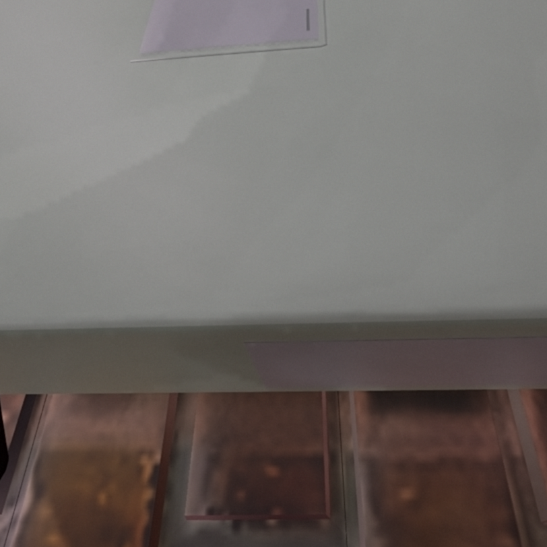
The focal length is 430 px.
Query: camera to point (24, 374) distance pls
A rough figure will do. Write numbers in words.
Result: twelve centimetres
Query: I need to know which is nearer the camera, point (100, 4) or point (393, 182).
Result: point (393, 182)
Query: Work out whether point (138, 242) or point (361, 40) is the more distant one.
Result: point (361, 40)
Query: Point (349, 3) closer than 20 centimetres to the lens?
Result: yep
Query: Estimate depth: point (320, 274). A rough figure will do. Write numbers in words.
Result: nine centimetres
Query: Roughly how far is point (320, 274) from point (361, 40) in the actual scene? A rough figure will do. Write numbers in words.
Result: seven centimetres
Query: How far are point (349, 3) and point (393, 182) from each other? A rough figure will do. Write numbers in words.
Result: seven centimetres
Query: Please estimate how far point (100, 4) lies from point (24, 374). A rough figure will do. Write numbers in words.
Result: twelve centimetres
